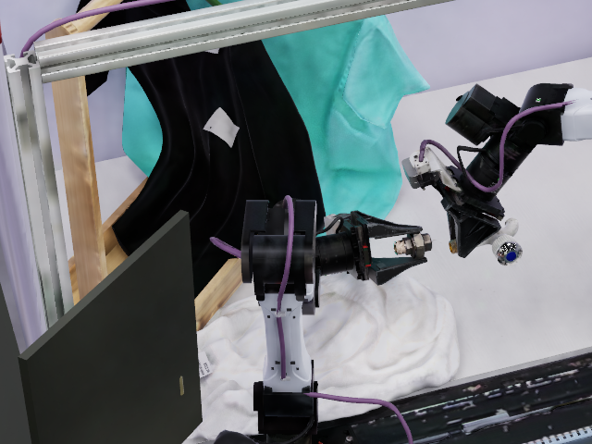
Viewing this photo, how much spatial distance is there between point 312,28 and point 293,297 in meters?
0.615

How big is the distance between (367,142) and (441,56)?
363mm

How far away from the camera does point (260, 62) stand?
2562mm

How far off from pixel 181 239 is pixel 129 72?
1113 mm

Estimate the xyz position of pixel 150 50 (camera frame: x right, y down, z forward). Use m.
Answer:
(-0.138, -0.163, 1.676)

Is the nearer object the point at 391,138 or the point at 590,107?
the point at 590,107

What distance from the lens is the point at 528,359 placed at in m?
2.648

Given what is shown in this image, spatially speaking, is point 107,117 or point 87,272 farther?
point 107,117

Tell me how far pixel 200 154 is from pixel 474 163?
49.7 cm

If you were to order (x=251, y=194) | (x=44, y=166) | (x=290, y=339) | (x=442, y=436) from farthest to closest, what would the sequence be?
(x=251, y=194) > (x=442, y=436) > (x=290, y=339) > (x=44, y=166)

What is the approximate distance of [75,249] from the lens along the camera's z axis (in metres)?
2.569

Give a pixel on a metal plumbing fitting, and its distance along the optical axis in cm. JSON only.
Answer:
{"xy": [415, 243], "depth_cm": 252.0}

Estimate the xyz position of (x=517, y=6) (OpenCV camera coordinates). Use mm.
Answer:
(393, -384, 3141)

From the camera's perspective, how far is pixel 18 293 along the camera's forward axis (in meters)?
2.617

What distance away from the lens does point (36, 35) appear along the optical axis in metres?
1.675

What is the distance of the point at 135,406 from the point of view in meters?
1.837

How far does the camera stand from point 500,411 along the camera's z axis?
2561mm

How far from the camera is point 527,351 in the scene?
8.734 feet
